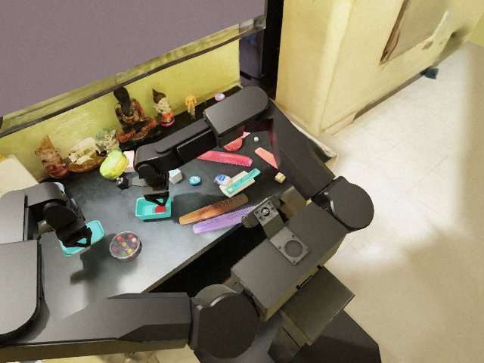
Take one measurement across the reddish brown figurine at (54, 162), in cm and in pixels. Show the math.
Physical span: about 15.2 cm
Opposite edges: (41, 140), (63, 177)
Apparent span = sqrt((63 - 41)^2 + (177 - 140)^2) = 43 px
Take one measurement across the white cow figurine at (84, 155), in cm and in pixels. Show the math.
Physical span: about 11.0 cm
Opposite edges: (77, 140), (91, 169)
Apparent span = sqrt((91 - 77)^2 + (169 - 140)^2) = 32 px
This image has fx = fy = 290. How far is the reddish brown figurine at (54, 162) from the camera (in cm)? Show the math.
Distance from the camera = focal length * physical span / apparent span = 290 * 15.2 / 43 = 102.5 cm
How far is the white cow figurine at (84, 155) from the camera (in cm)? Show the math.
Distance from the camera = focal length * physical span / apparent span = 290 * 11.0 / 32 = 99.7 cm
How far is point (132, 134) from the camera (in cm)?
110.0
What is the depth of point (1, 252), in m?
0.50
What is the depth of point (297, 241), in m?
0.65
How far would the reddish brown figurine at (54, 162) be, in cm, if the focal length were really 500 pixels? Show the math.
Distance from the camera = focal length * physical span / apparent span = 500 * 15.2 / 43 = 176.7 cm
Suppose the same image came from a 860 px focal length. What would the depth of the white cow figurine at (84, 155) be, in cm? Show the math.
Distance from the camera = focal length * physical span / apparent span = 860 * 11.0 / 32 = 295.6 cm
